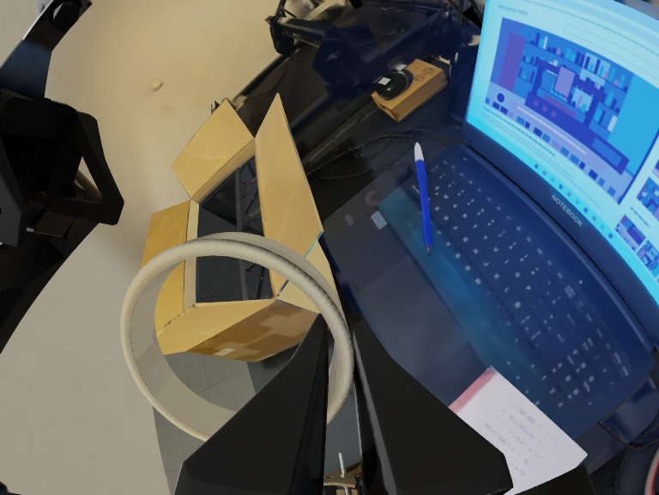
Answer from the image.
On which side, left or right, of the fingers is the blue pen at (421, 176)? right
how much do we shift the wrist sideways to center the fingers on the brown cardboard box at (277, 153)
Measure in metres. left 0.065
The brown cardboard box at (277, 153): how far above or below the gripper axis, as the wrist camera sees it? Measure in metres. up 0.010
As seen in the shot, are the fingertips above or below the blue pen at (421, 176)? below
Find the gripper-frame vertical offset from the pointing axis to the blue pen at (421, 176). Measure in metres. down 0.016
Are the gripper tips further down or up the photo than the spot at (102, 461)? up
